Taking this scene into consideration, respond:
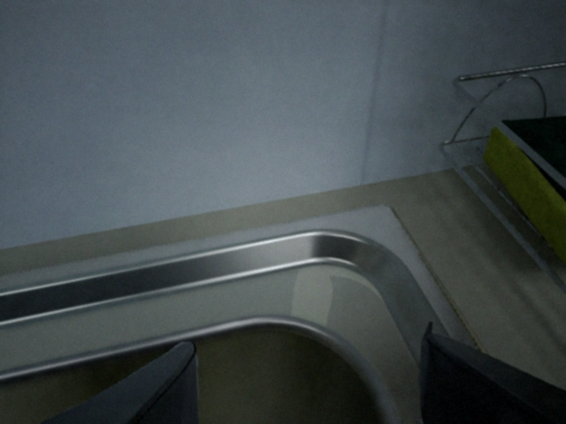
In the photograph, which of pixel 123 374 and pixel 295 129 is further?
pixel 295 129

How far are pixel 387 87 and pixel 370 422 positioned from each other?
190 mm

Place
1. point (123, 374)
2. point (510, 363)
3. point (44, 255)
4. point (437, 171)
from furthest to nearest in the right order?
point (437, 171)
point (44, 255)
point (123, 374)
point (510, 363)

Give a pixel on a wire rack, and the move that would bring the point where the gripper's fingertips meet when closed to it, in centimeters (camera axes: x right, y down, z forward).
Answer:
[543, 162], offset (12.1, -5.4, 13.9)

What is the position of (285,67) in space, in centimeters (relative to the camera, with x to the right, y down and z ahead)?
(0.1, -8.0, 26.9)

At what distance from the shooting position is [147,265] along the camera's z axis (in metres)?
0.284

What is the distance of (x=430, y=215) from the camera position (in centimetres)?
31.9

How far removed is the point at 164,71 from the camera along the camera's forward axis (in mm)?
252

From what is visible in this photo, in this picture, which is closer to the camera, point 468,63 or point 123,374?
point 123,374

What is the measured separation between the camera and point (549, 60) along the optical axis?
12.36 inches

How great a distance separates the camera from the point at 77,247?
29.9 cm

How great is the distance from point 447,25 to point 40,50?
8.50 inches

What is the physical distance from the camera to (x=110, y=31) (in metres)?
0.233

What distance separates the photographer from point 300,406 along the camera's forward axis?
0.326 meters

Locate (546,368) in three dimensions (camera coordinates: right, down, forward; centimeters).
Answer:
(12.8, 7.6, 23.7)

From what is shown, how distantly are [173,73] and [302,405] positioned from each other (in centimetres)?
22.3

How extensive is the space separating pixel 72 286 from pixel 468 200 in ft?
0.837

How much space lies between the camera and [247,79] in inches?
10.54
